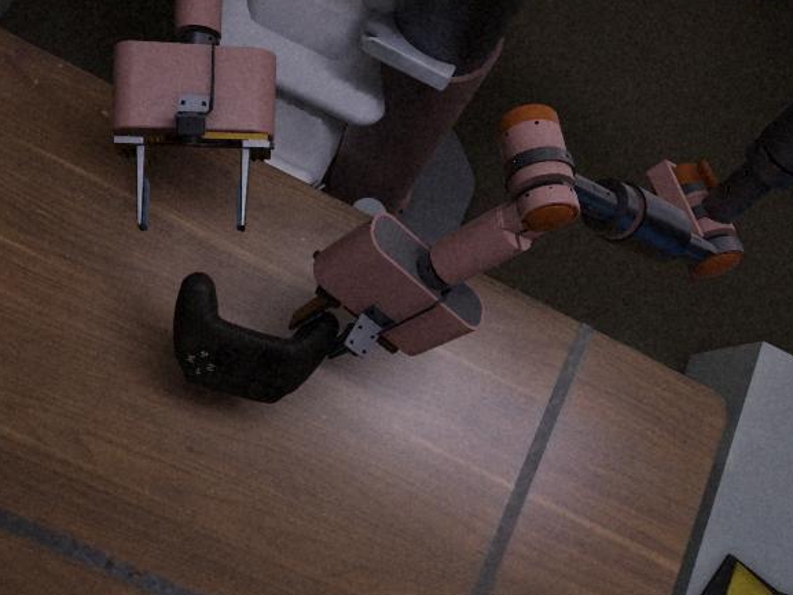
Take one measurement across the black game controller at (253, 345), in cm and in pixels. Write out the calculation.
Actual size ≈ 14.8 cm
Edges: (173, 320), (318, 366)
Apparent size = √((318 - 173)² + (366 - 320)²) = 152 px
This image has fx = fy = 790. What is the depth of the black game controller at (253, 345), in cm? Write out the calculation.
Distance from the camera = focal length × actual size / apparent size = 790 × 14.8 / 152 = 76.9 cm
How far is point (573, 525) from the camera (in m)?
0.94
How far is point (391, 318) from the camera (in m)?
0.73
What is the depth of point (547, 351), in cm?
98.8
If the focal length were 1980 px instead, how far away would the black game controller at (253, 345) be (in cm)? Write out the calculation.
Distance from the camera = focal length × actual size / apparent size = 1980 × 14.8 / 152 = 192.8 cm
